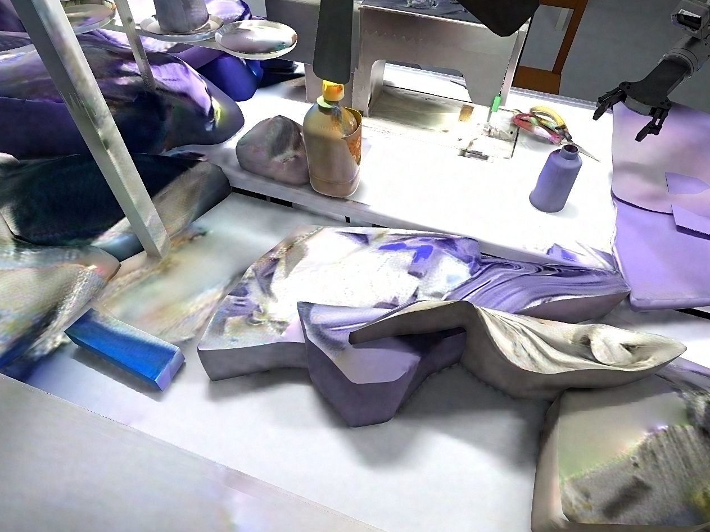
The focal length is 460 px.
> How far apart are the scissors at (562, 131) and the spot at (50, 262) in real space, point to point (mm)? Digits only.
972
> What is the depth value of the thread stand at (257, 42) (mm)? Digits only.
686
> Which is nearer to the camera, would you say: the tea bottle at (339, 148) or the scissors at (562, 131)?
tea bottle
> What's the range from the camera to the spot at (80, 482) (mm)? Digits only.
523
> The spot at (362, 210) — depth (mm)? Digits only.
825
